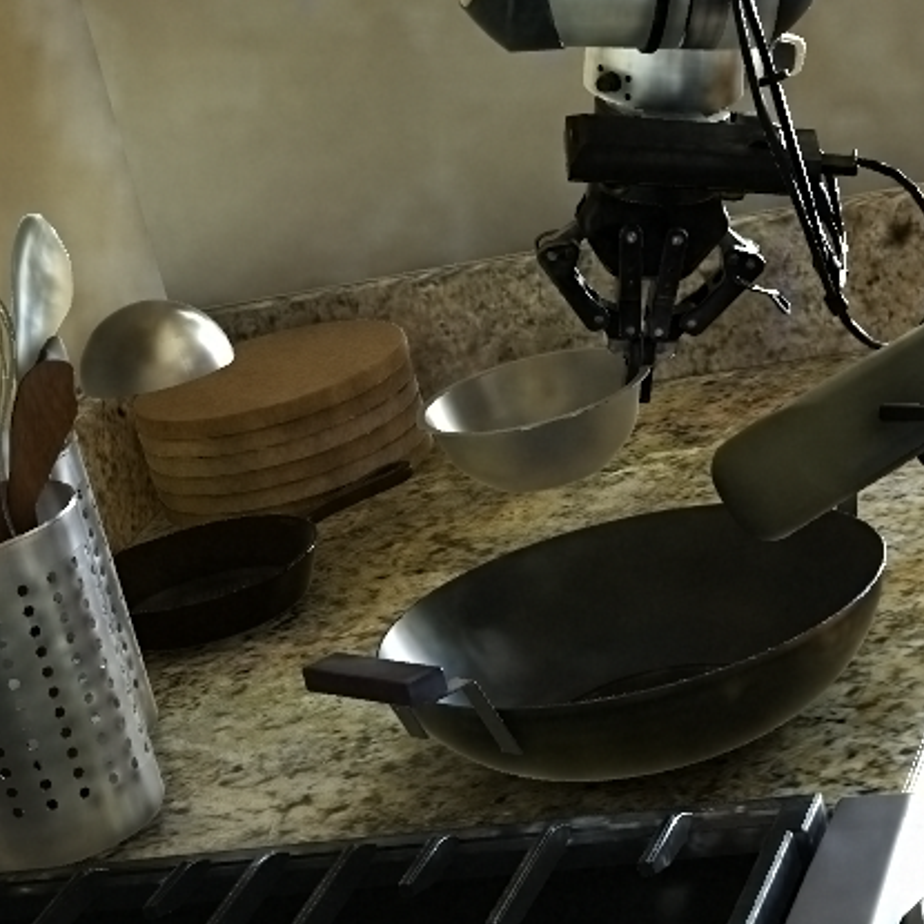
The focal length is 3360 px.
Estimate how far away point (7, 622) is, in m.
1.741
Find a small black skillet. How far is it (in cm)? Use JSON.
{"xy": [268, 555], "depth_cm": 216.0}
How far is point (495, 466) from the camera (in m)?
1.868
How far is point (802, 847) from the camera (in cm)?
151.4
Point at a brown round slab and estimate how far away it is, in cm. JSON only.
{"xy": [283, 453], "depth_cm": 222.8}
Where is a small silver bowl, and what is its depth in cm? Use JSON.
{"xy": [499, 446], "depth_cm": 185.7}
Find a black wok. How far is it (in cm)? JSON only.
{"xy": [682, 671], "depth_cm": 179.3}
